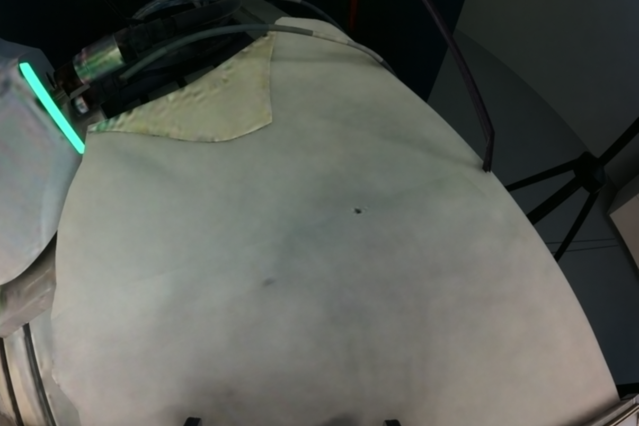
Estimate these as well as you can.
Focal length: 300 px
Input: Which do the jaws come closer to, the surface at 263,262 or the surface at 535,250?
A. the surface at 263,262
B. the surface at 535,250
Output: A. the surface at 263,262
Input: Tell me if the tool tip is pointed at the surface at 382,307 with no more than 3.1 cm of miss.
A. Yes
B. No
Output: B. No
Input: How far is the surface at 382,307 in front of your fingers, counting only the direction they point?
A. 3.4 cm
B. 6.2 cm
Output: A. 3.4 cm
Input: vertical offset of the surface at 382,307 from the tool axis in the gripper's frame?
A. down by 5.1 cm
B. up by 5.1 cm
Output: B. up by 5.1 cm
